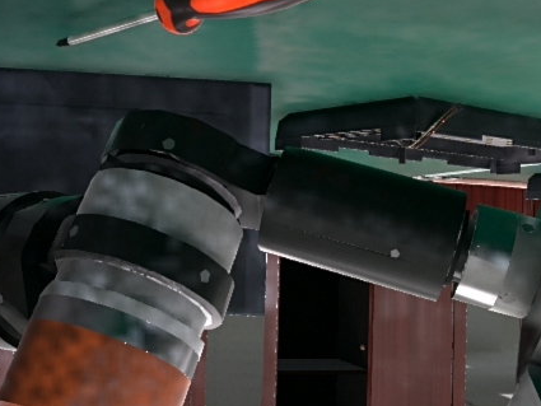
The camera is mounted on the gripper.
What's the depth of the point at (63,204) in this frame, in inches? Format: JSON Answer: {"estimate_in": 14.7}
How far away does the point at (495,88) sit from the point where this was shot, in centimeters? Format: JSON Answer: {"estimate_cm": 67.7}
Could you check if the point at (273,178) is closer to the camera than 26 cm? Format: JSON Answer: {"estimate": false}
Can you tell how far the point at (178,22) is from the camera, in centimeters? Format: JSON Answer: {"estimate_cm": 39.2}
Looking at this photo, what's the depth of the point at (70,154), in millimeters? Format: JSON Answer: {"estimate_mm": 634}
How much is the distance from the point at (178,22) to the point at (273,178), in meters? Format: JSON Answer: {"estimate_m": 0.095}
